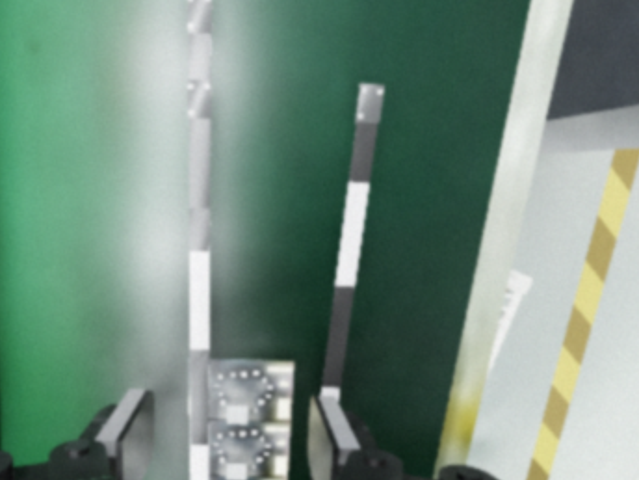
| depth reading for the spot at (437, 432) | 0.177 m |
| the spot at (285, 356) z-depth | 0.166 m |
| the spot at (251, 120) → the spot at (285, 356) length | 0.076 m |
